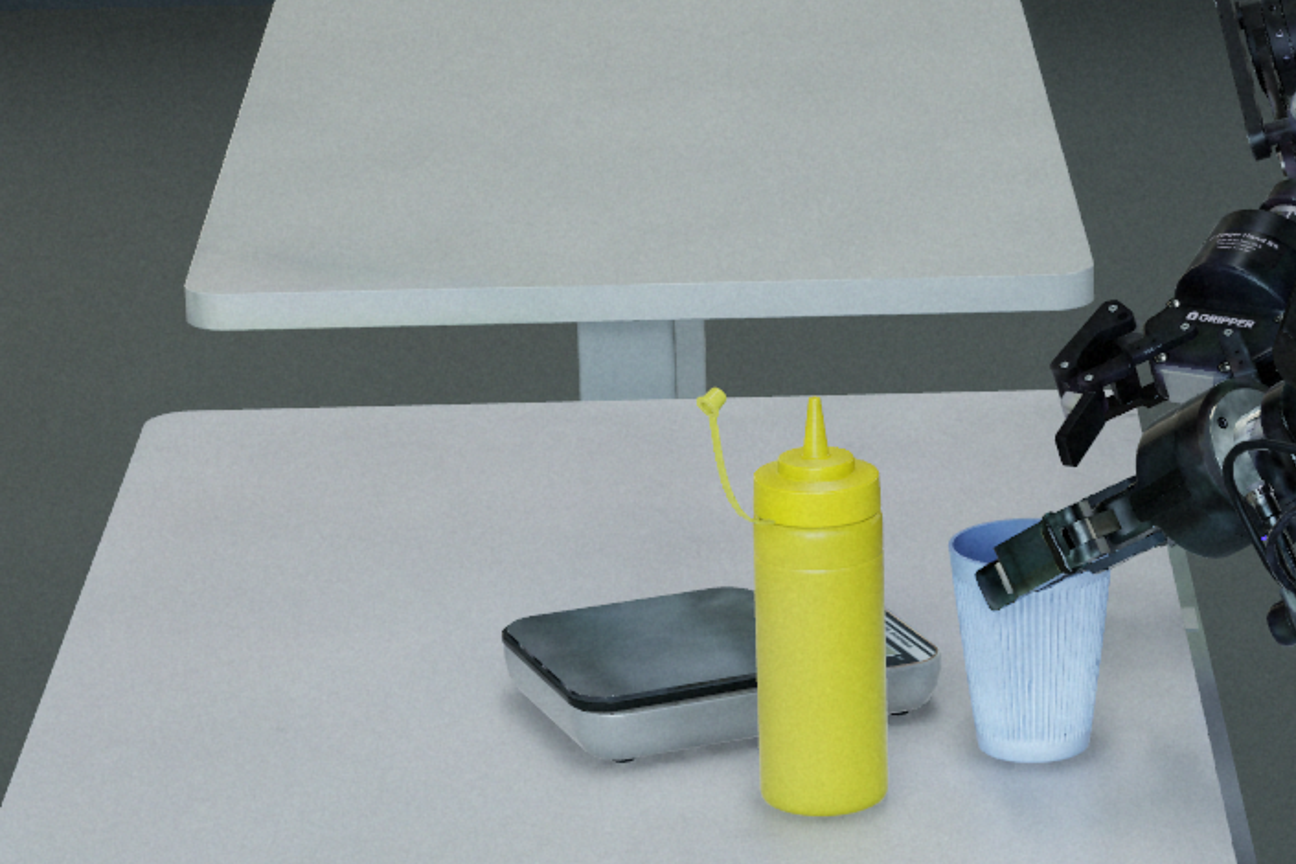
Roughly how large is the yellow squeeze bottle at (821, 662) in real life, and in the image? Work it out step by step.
Real size ≈ 14.5 cm
Edges: (818, 529), (825, 815)
Size in pixels = √((825 - 818)² + (815 - 529)²) = 286 px
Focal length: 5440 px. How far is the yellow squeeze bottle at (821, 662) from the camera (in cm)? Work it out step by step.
Distance = focal length × real size / size in pixels = 5440 × 14.5 / 286 = 275.8 cm
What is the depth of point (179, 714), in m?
2.797
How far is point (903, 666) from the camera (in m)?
2.757
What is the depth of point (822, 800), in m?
2.637
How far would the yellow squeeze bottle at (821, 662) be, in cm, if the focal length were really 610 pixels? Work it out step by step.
Distance = focal length × real size / size in pixels = 610 × 14.5 / 286 = 30.9 cm
